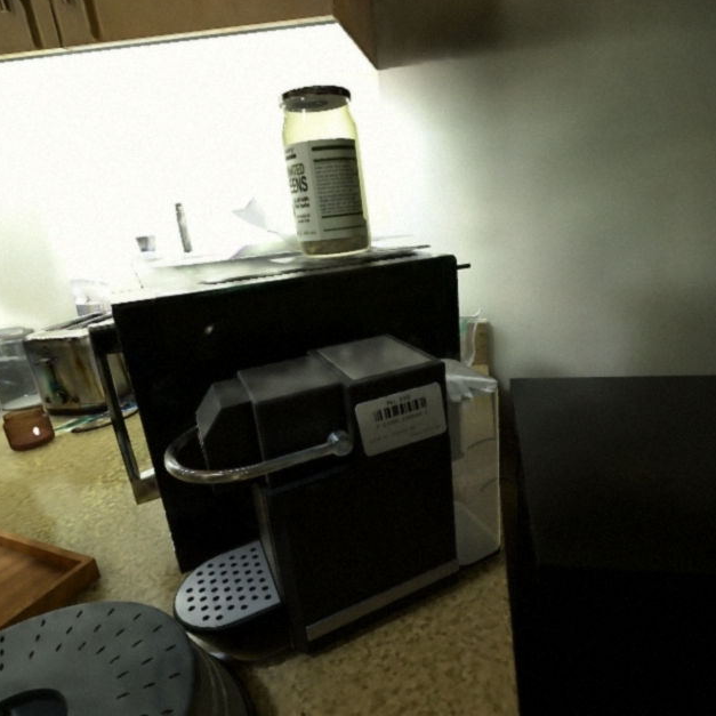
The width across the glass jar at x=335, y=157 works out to 8.8 centimeters.
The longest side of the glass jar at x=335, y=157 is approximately 17.4 centimeters.
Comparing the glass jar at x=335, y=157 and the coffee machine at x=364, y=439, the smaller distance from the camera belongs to the coffee machine.
